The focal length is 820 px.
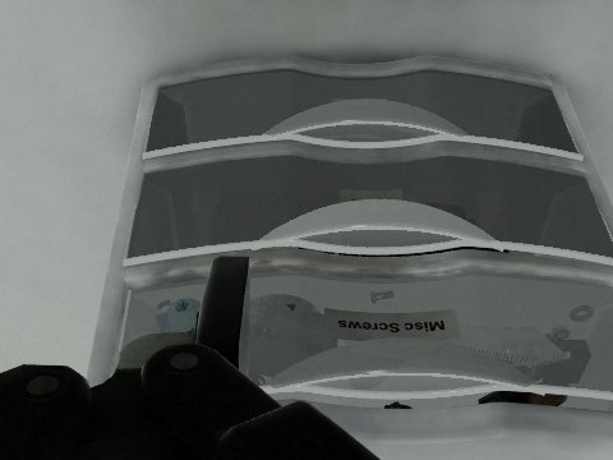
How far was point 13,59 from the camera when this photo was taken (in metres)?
0.336

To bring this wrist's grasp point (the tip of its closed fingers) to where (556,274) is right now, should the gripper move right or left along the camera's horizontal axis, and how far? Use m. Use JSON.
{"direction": "right", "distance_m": 0.054}

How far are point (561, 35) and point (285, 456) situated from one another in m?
0.288

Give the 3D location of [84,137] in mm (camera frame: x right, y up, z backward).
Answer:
(-99, 41, -366)

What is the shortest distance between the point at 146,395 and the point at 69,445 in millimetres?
13

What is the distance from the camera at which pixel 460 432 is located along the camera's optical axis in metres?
0.221

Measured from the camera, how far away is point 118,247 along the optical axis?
27.6cm

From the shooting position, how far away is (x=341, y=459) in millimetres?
88

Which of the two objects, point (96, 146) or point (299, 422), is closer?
point (299, 422)

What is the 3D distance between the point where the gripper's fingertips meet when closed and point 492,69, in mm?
193

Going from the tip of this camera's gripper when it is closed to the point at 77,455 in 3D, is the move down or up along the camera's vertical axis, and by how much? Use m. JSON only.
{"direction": "down", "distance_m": 0.019}

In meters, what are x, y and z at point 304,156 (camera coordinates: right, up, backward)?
(-0.001, 0.026, -0.296)

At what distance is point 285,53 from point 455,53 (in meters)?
0.070

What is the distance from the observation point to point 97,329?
253mm

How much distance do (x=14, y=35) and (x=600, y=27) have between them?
23.6 centimetres

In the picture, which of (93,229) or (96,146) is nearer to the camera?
(96,146)

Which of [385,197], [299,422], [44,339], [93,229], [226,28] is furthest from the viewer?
[44,339]

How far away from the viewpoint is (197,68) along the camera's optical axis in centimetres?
33.9

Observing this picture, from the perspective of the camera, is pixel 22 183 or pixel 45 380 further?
pixel 22 183

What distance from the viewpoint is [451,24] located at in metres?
0.331

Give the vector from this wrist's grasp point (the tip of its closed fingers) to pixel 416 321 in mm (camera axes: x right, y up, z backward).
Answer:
(8, -17, -78)

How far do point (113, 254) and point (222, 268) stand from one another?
13.5cm

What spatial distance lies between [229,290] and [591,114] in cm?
27.1

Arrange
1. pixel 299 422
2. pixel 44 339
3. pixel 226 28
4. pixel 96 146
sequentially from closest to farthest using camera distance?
pixel 299 422 → pixel 226 28 → pixel 96 146 → pixel 44 339

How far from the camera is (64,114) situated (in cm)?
35.7

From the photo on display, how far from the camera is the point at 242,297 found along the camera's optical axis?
5.46 inches

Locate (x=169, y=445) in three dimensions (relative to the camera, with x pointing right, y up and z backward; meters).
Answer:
(-0.019, -0.029, -0.112)
